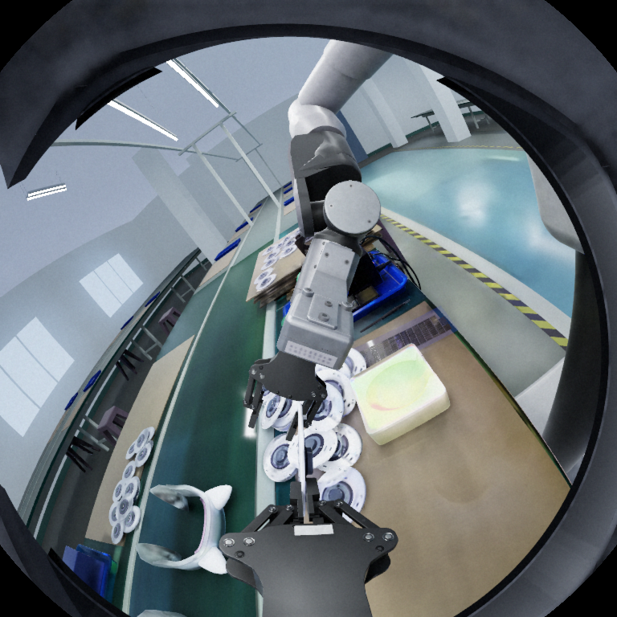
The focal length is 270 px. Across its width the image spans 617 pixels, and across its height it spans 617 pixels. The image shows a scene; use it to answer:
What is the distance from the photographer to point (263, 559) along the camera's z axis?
0.275 ft

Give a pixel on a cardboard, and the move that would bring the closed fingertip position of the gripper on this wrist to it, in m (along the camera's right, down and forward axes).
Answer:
(151,390), offset (-0.679, 0.231, 0.824)

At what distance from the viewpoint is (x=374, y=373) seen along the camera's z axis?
15.88 inches

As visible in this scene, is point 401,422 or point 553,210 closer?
point 553,210

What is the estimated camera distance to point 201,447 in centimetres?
55.1

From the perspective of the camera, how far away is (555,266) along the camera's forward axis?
1.065m

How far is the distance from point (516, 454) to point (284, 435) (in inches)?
14.83

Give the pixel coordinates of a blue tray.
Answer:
(394, 275)

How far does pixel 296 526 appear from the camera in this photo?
10.9 cm

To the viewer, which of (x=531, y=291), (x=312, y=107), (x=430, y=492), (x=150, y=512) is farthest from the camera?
(x=531, y=291)

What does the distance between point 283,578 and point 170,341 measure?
1.525 meters

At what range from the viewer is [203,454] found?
1.736 ft

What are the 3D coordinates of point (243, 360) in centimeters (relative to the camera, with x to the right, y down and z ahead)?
(-19.0, 15.2, 76.0)

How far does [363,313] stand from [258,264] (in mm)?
737

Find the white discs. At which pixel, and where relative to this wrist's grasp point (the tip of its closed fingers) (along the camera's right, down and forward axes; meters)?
(120, 510), offset (-0.507, 0.421, 0.284)

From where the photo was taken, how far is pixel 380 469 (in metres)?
0.311

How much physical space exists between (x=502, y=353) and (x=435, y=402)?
38.98 inches

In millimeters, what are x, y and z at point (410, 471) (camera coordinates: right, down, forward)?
(133, 211, 285)

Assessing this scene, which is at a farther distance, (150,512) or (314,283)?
(150,512)

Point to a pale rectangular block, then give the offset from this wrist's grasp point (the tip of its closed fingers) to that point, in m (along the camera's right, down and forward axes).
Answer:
(409, 403), offset (0.138, 0.000, 0.159)

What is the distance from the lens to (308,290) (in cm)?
18.1
